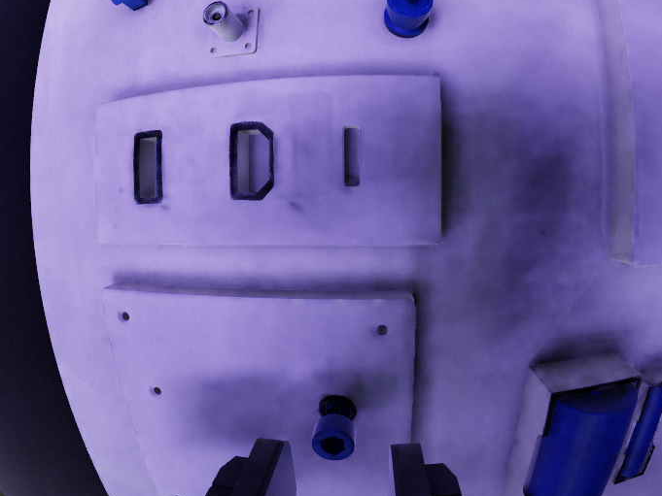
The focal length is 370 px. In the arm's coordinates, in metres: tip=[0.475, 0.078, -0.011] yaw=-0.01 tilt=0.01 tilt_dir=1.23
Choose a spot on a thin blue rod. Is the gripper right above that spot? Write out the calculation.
Thin blue rod: pixel (646, 431)
Going straight down, the gripper lands at: (348, 396)
Error right in the picture ≈ 0.123 m
Error up in the picture ≈ -0.032 m
Picture right, in the arm's axes = (cos(yaw), sin(yaw)) = (cos(-0.01), sin(-0.01)) = (1.000, -0.010)
Picture up, in the arm's axes = (-sin(yaw), cos(yaw)) = (0.010, 1.000)
Move = error right · picture right + error up · picture up = 0.123 · (1.000, -0.010) + (-0.032) · (0.010, 1.000) = (0.123, -0.033) m
New position = tip + move = (0.475, 0.078) + (0.123, -0.033) = (0.598, 0.045) m
Length of the move = √(0.123² + (-0.033)²) = 0.127 m
Lined up (within 0.02 m)? 0.127 ≥ 0.02, so no
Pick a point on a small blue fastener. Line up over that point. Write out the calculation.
Small blue fastener: pixel (331, 433)
Going straight down, the gripper lands at: (348, 396)
Error right in the picture ≈ -0.003 m
Error up in the picture ≈ -0.001 m
Picture right, in the arm's axes = (cos(yaw), sin(yaw)) = (cos(-0.01), sin(-0.01)) = (1.000, -0.010)
Picture up, in the arm's axes = (-sin(yaw), cos(yaw)) = (0.010, 1.000)
Move = error right · picture right + error up · picture up = -0.003 · (1.000, -0.010) + (-0.001) · (0.010, 1.000) = (-0.003, -0.001) m
New position = tip + move = (0.475, 0.078) + (-0.003, -0.001) = (0.472, 0.077) m
Length of the move = √((-0.003)² + (-0.001)²) = 0.003 m
Lined up before the move (within 0.02 m)? 0.003 < 0.02, so yes
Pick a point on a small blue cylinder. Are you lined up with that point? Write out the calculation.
Small blue cylinder: pixel (398, 18)
Going straight down, the gripper lands at: (348, 396)
Error right in the picture ≈ 0.016 m
Error up in the picture ≈ 0.115 m
Picture right, in the arm's axes = (cos(yaw), sin(yaw)) = (cos(-0.01), sin(-0.01)) = (1.000, -0.010)
Picture up, in the arm's axes = (-sin(yaw), cos(yaw)) = (0.010, 1.000)
Move = error right · picture right + error up · picture up = 0.016 · (1.000, -0.010) + 0.115 · (0.010, 1.000) = (0.017, 0.115) m
New position = tip + move = (0.475, 0.078) + (0.017, 0.115) = (0.492, 0.193) m
Length of the move = √(0.017² + 0.115²) = 0.116 m
Lined up (within 0.02 m)? 0.116 ≥ 0.02, so no
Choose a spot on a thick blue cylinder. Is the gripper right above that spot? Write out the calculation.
Thick blue cylinder: pixel (579, 469)
Going straight down, the gripper lands at: (348, 396)
Error right in the picture ≈ 0.076 m
Error up in the picture ≈ -0.023 m
Picture right, in the arm's axes = (cos(yaw), sin(yaw)) = (cos(-0.01), sin(-0.01)) = (1.000, -0.010)
Picture up, in the arm's axes = (-sin(yaw), cos(yaw)) = (0.010, 1.000)
Move = error right · picture right + error up · picture up = 0.076 · (1.000, -0.010) + (-0.023) · (0.010, 1.000) = (0.076, -0.024) m
New position = tip + move = (0.475, 0.078) + (0.076, -0.024) = (0.551, 0.054) m
Length of the move = √(0.076² + (-0.024)²) = 0.080 m
Lined up (within 0.02 m)? 0.080 ≥ 0.02, so no
